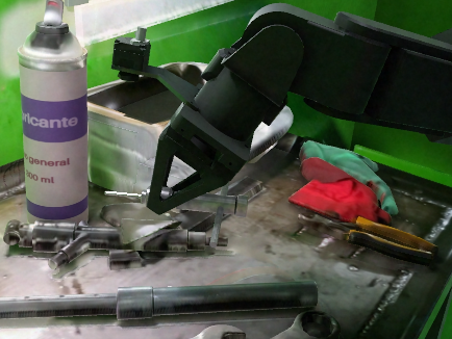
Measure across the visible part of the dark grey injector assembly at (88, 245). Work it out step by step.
True size ≈ 20.1 cm
Edges: (6, 243), (204, 248)
Size in the image = √((204 − 6)² + (248 − 243)²) = 198 px
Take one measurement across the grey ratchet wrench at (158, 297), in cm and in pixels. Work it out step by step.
True size ≈ 2.4 cm
Edges: (158, 288), (159, 314)
Size in the image = √((159 − 158)² + (314 − 288)²) = 26 px
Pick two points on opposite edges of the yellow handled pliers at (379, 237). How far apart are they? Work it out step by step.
True size ≈ 16.2 cm
Edges: (303, 213), (435, 256)
Size in the image = √((435 − 303)² + (256 − 213)²) = 139 px
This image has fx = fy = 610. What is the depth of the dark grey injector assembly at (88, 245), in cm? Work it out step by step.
Distance from the camera = focal length × true size / size in the image = 610 × 20.1 / 198 = 61.9 cm
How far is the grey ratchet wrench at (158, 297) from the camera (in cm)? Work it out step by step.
Distance from the camera = focal length × true size / size in the image = 610 × 2.4 / 26 = 56.3 cm
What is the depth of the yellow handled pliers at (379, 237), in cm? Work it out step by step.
Distance from the camera = focal length × true size / size in the image = 610 × 16.2 / 139 = 71.1 cm
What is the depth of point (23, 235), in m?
0.622
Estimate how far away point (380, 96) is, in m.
0.501
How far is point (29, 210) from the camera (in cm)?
66.2
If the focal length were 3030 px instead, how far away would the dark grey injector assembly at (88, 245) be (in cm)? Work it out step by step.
Distance from the camera = focal length × true size / size in the image = 3030 × 20.1 / 198 = 307.6 cm
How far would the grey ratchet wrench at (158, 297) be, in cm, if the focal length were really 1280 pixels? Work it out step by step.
Distance from the camera = focal length × true size / size in the image = 1280 × 2.4 / 26 = 118.2 cm
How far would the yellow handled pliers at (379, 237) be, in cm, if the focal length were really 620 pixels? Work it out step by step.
Distance from the camera = focal length × true size / size in the image = 620 × 16.2 / 139 = 72.3 cm
